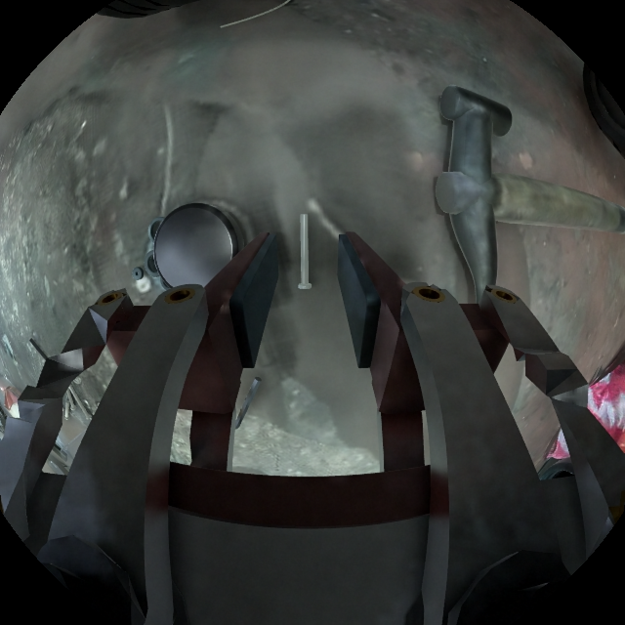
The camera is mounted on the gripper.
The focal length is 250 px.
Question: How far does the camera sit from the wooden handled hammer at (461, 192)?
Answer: 9.5 cm

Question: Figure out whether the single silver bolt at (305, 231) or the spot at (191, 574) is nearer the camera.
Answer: The spot at (191, 574)

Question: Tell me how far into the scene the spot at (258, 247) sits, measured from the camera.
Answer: 8.3 cm

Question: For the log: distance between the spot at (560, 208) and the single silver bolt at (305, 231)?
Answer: 15.5 cm

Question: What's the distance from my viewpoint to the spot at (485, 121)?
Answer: 8.3 cm

